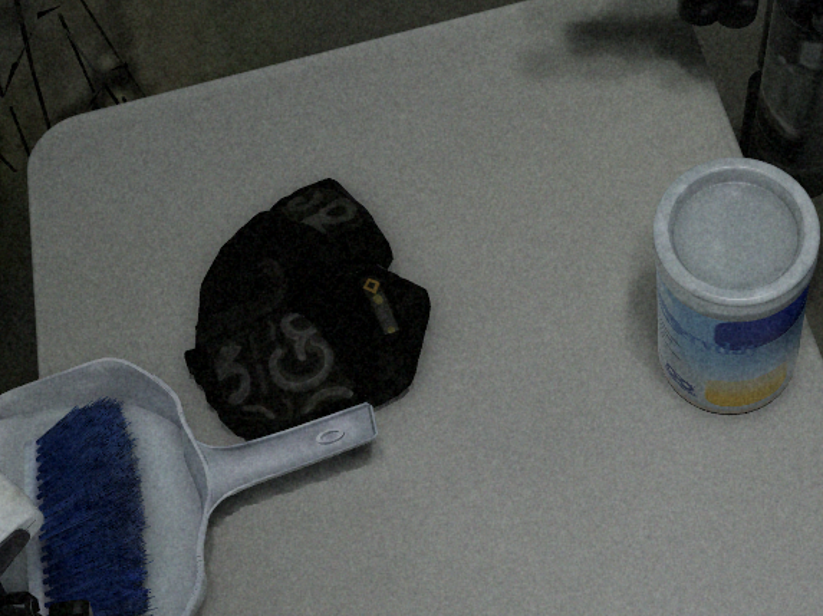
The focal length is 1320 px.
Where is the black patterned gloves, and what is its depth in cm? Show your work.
Position in the image: (260, 366)
Opposite edges: (205, 395), (393, 256)
Span in pixels = √((393 − 205)² + (395 − 256)²) = 234 px
True span ≈ 18.1 cm
Distance = focal length × true span / span in pixels = 1320 × 18.1 / 234 = 102.1 cm
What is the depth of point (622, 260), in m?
1.079
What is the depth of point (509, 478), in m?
0.993
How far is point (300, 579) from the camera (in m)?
0.965
